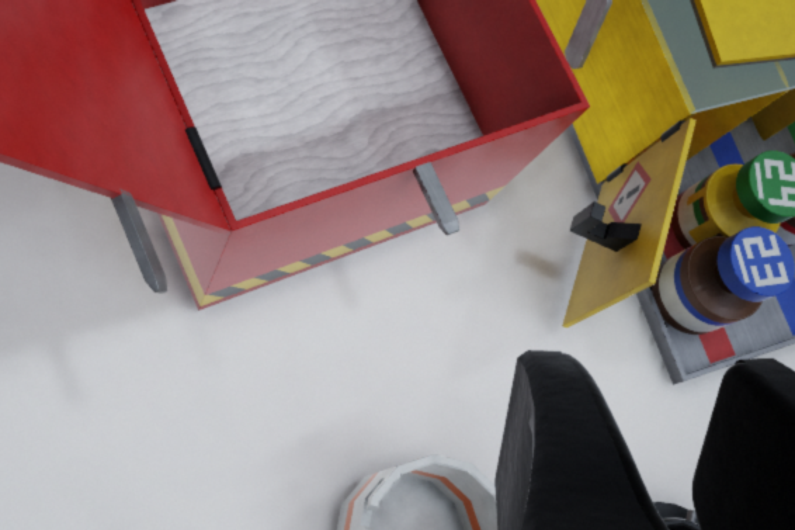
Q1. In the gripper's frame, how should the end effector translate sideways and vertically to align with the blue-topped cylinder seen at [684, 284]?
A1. It's 141 millimeters to the right and 127 millimeters down in the gripper's frame.

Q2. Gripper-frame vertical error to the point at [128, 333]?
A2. The gripper's vertical error to the point at [128, 333], expressed in its own frame, is 134 millimeters down.

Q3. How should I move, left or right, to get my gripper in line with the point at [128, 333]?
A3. Confirmed: left.

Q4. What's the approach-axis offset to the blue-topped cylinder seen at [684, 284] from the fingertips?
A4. 310 millimeters from the fingertips.

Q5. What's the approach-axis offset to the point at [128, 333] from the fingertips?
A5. I'd say 275 millimeters.

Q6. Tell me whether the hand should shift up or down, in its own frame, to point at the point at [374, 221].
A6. In the tool frame, the vertical direction toward the point at [374, 221] is down.

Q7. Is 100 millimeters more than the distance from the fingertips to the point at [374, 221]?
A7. No.

